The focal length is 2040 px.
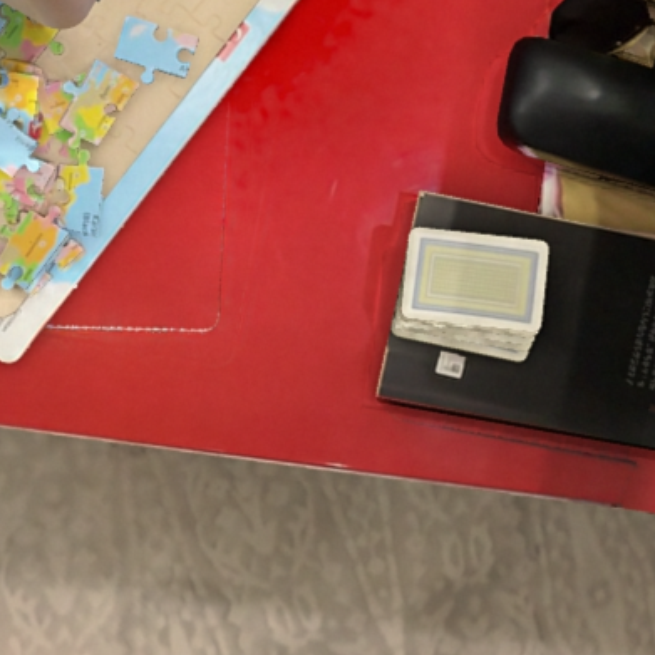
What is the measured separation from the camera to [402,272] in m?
1.301

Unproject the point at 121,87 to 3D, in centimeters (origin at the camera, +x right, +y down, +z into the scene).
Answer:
(-13.4, -15.6, 134.7)

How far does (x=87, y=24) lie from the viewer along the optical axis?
1.356 metres

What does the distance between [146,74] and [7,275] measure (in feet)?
0.525

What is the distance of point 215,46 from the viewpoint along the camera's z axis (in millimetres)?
1353

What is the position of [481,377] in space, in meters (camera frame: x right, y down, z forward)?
(0.099, 0.032, 1.302)

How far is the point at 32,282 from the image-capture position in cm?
133.3

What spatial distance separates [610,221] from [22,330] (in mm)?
389

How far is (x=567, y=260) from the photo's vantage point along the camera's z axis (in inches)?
51.59

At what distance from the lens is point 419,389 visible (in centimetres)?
130.2

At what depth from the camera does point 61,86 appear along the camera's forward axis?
134.7 centimetres

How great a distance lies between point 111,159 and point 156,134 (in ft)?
0.111

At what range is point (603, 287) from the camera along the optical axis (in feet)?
4.292

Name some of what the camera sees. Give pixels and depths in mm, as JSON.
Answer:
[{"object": "thick black book", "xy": [613, 371], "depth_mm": 1302}]

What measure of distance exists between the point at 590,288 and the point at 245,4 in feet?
0.968
